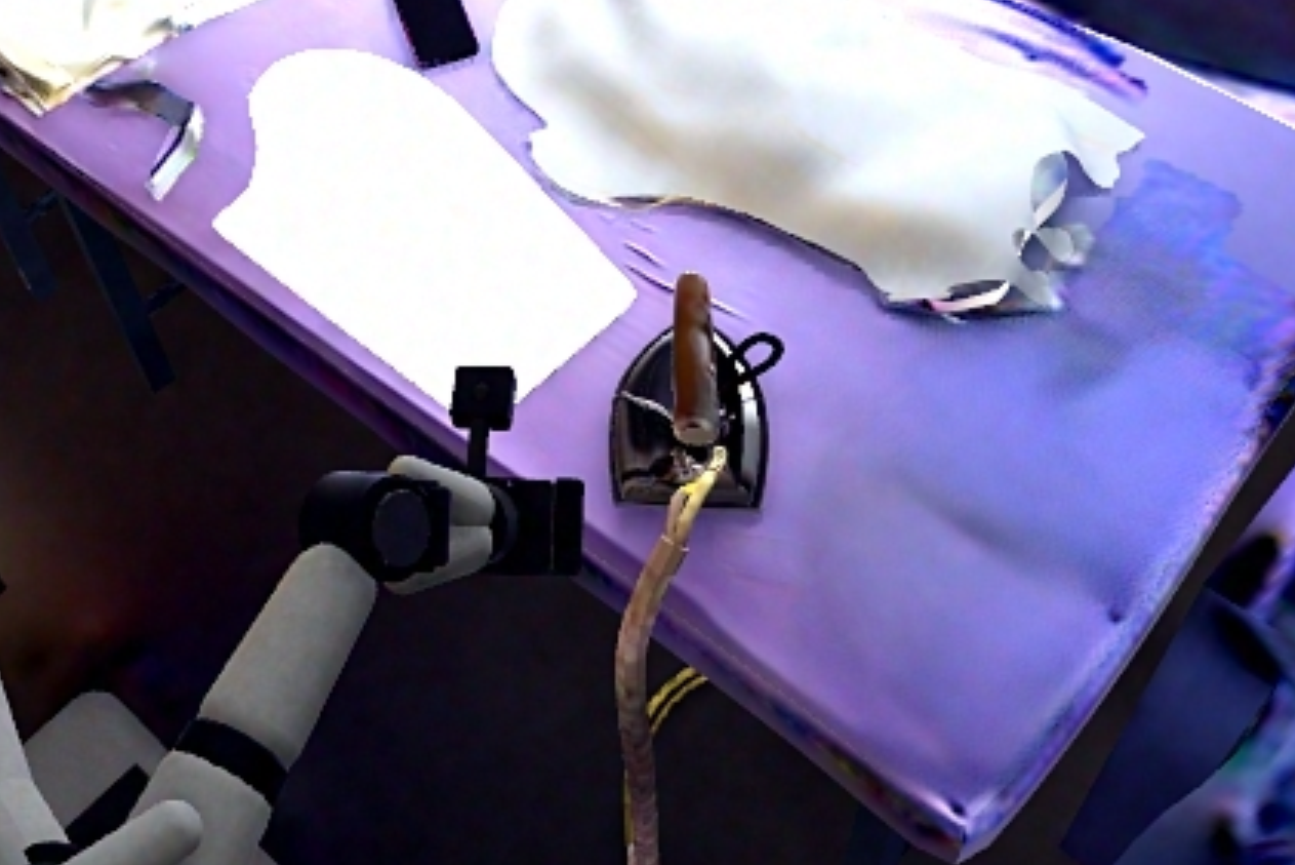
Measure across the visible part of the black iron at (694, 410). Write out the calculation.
Physical span ~ 14.2 cm
Edges: (612, 400), (768, 419)
Span in pixels = sqrt((768 - 612)**2 + (419 - 400)**2) = 157 px
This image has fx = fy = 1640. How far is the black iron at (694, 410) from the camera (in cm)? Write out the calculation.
Distance = focal length * physical span / span in pixels = 1640 * 14.2 / 157 = 148.3 cm
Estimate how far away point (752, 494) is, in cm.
143.6
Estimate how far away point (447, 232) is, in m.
1.66
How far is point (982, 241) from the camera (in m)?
1.53
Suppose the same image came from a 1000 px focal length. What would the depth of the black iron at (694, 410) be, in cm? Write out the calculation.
Distance = focal length * physical span / span in pixels = 1000 * 14.2 / 157 = 90.4 cm
